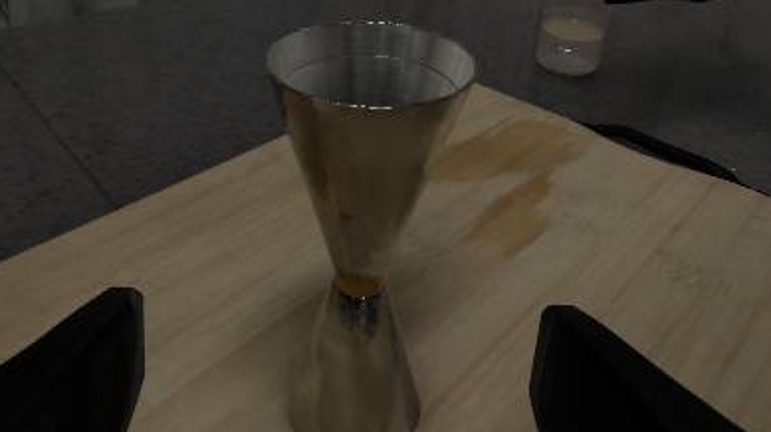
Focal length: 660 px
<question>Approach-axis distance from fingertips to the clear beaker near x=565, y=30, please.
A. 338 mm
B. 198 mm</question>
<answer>A.</answer>
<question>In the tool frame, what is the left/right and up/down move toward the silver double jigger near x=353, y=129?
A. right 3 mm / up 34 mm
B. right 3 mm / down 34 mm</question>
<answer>A.</answer>
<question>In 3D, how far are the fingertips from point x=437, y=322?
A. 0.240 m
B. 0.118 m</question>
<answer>B.</answer>
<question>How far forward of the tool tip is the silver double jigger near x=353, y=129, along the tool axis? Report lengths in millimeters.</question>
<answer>19 mm</answer>
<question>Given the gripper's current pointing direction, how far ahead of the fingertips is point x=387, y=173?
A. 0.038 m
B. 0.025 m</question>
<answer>B.</answer>
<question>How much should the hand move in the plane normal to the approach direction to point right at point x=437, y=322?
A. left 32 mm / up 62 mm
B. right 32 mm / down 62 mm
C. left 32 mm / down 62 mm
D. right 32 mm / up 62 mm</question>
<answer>B.</answer>
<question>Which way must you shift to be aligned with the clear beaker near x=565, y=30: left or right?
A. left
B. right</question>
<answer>B.</answer>
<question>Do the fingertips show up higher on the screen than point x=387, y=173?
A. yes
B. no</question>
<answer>B.</answer>
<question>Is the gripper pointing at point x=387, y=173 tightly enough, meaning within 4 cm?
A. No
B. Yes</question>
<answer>B.</answer>
